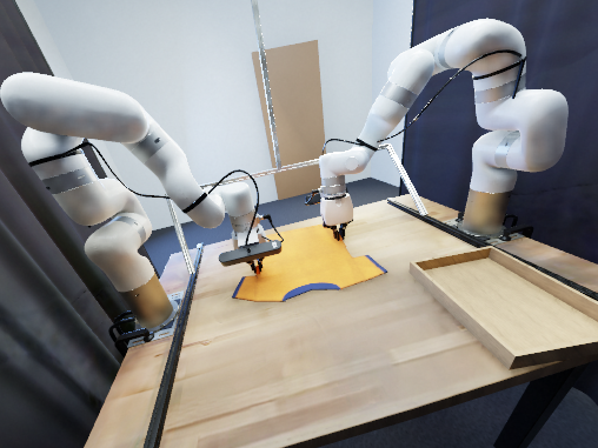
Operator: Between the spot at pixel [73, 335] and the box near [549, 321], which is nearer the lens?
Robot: box near [549, 321]
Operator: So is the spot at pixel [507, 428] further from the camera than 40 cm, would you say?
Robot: Yep.
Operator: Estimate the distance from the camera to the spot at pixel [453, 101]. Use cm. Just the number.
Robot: 128.7
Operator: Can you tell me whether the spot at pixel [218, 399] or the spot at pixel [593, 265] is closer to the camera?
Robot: spot at pixel [218, 399]
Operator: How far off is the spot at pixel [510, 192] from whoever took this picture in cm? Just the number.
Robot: 74.6
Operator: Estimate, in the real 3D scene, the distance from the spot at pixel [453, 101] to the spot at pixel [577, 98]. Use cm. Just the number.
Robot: 46.0
